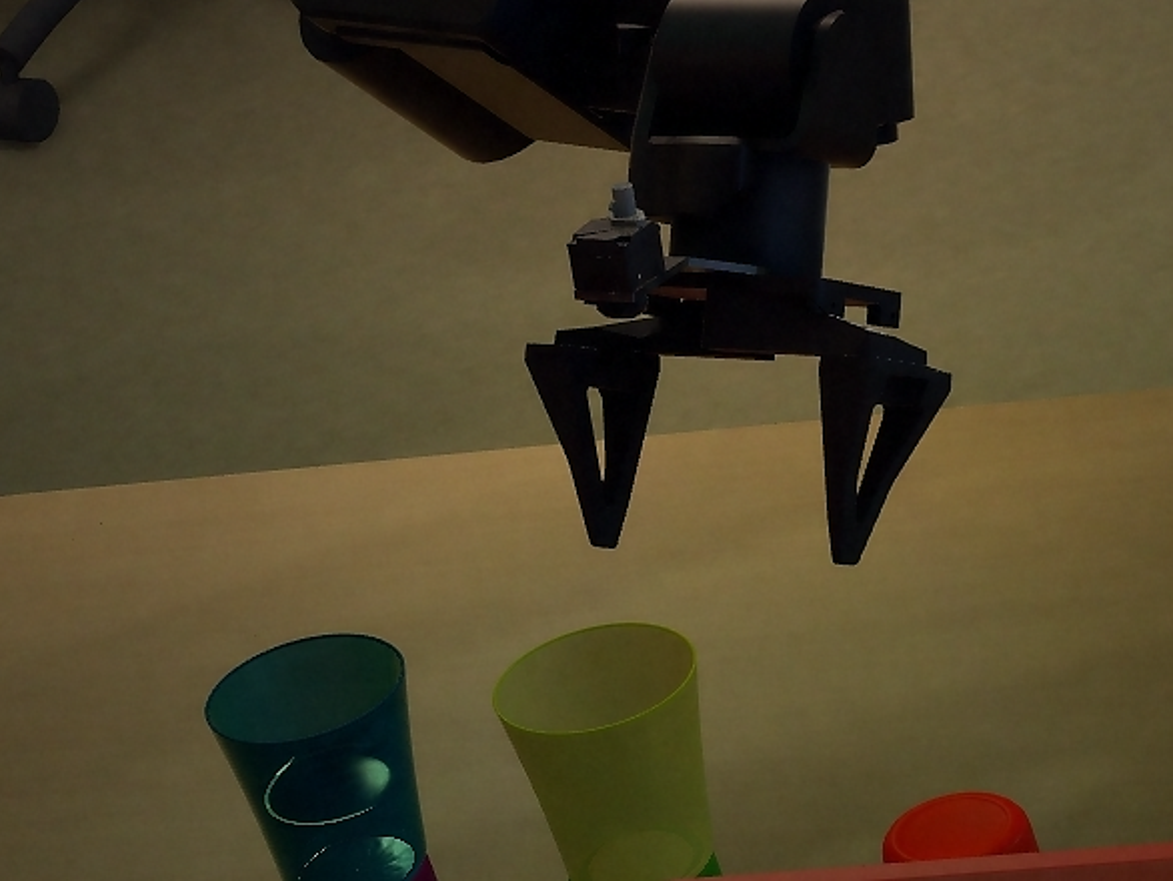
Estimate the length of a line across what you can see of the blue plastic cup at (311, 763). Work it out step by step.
True span ≈ 6.7 cm
Opposite edges: (234, 773), (412, 752)
Span in pixels = √((412 - 234)² + (773 - 752)²) = 179 px
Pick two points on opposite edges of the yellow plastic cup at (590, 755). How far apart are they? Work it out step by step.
True span ≈ 6.7 cm
Opposite edges: (522, 762), (702, 746)
Span in pixels = √((702 - 522)² + (762 - 746)²) = 181 px
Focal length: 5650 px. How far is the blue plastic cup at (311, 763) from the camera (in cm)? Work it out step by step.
Distance = focal length · true span / span in pixels = 5650 · 6.7 / 179 = 211.5 cm
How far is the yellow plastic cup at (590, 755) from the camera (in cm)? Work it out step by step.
Distance = focal length · true span / span in pixels = 5650 · 6.7 / 181 = 209.1 cm
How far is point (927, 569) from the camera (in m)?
2.44
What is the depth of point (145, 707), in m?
2.48
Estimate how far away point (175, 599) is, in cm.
255.9
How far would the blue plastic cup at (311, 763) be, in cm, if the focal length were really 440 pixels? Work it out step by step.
Distance = focal length · true span / span in pixels = 440 · 6.7 / 179 = 16.5 cm
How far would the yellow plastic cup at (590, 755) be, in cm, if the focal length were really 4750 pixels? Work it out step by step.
Distance = focal length · true span / span in pixels = 4750 · 6.7 / 181 = 175.8 cm
